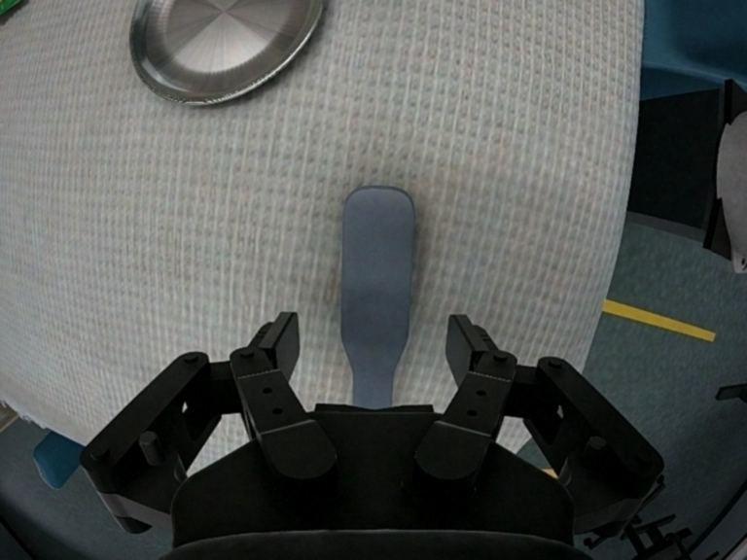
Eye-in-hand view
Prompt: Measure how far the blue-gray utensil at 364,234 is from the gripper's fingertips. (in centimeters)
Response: 5.6 cm.

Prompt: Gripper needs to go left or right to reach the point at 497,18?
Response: Right.

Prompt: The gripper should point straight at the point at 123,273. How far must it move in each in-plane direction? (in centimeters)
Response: 19.2 cm to the left; 0.7 cm up.

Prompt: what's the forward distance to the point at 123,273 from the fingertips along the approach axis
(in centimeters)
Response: 7.5 cm.

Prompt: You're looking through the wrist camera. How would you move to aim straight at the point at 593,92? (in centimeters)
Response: 15.1 cm to the right; 13.7 cm up.

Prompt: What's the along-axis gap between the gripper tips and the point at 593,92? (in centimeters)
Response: 7.3 cm.

